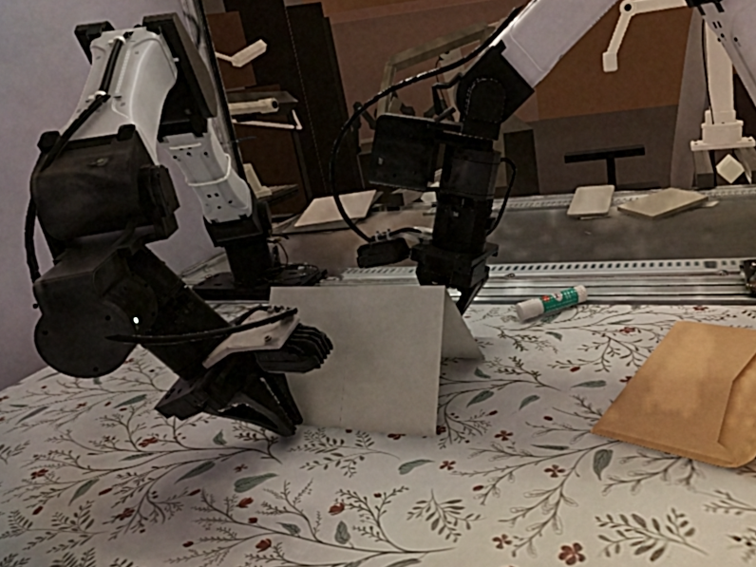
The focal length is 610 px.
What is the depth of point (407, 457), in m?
0.491
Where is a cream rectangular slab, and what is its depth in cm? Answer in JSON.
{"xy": [585, 204], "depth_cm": 111.8}
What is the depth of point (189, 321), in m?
0.475
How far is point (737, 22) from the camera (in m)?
0.564
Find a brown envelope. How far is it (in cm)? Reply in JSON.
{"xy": [712, 380], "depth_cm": 52.3}
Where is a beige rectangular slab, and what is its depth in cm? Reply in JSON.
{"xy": [662, 206], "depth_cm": 104.0}
